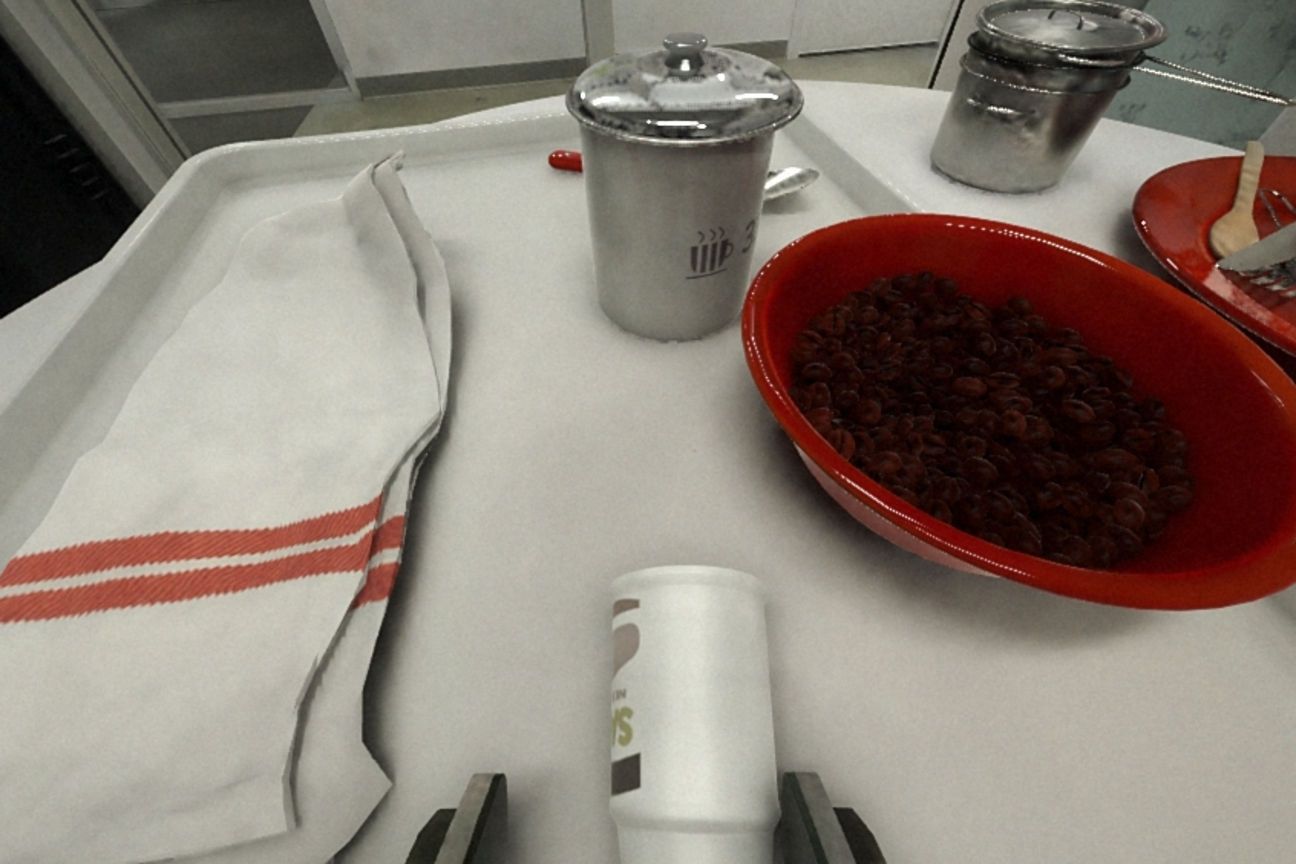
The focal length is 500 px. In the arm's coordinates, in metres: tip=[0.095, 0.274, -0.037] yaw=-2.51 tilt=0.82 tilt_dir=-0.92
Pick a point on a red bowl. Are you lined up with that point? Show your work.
Red bowl: at (1284, 513)
Going straight down, the gripper lands at: (647, 796)
Error right in the picture ~ 0.160 m
Error up in the picture ~ 0.051 m
Picture right, in the arm's axes = (cos(yaw), sin(yaw)) = (cos(-2.51), sin(-2.51)) = (-0.807, -0.590)
Picture up, in the arm's axes = (-sin(yaw), cos(yaw)) = (0.590, -0.807)
Move = error right * picture right + error up * picture up = 0.160 * (-0.807, -0.590) + 0.051 * (0.590, -0.807) = (-0.099, -0.136) m
Target = tip + move = (0.095, 0.274) + (-0.099, -0.136) = (-0.004, 0.138) m
Length of the move = sqrt((-0.099)**2 + (-0.136)**2) = 0.168 m
Lined up (within 0.02 m)? 0.168 >= 0.02, so no
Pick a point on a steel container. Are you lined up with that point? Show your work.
Steel container: at (985, 132)
Going straight down, the gripper lands at: (647, 796)
Error right in the picture ~ 0.223 m
Error up in the picture ~ 0.328 m
Picture right, in the arm's axes = (cos(yaw), sin(yaw)) = (cos(-2.51), sin(-2.51)) = (-0.807, -0.590)
Picture up, in the arm's axes = (-sin(yaw), cos(yaw)) = (0.590, -0.807)
Move = error right * picture right + error up * picture up = 0.223 * (-0.807, -0.590) + 0.328 * (0.590, -0.807) = (0.014, -0.396) m
Target = tip + move = (0.095, 0.274) + (0.014, -0.396) = (0.109, -0.122) m
Length of the move = sqrt(0.014**2 + (-0.396)**2) = 0.396 m
Lined up (within 0.02 m)? 0.396 >= 0.02, so no
